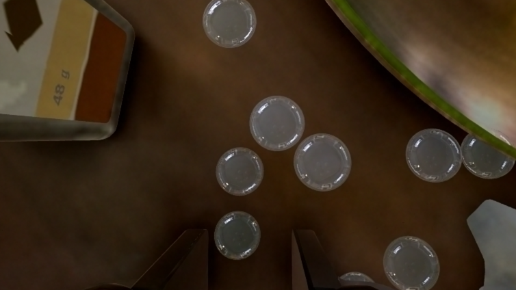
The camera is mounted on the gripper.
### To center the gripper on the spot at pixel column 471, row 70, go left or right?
right

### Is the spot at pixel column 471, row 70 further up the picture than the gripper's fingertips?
yes

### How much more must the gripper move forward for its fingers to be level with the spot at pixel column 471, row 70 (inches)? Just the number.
0.2

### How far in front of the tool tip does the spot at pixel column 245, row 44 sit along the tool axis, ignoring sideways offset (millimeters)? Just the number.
5

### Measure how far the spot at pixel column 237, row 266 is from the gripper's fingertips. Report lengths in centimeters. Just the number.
0.8

